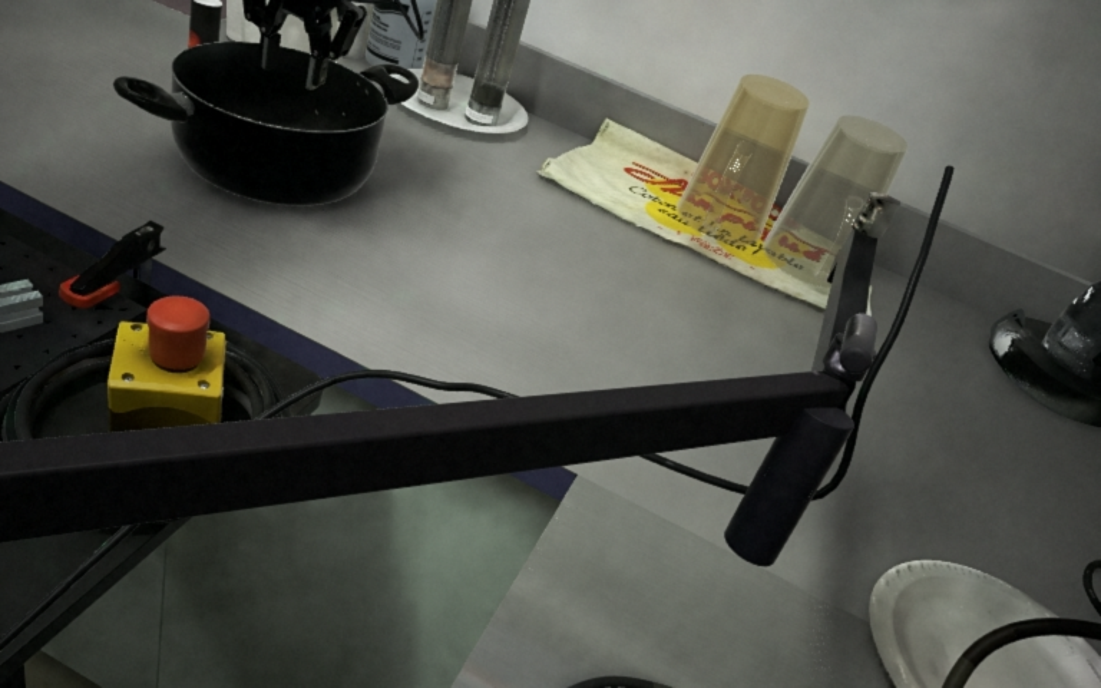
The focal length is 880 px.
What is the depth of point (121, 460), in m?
0.28
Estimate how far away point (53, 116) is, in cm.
102.2
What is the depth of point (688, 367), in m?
0.98
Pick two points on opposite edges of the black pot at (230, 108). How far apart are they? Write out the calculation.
Real size ≈ 26.6 cm
Edges: (126, 100), (379, 142)
Apparent size = √((379 - 126)² + (142 - 100)²) = 256 px
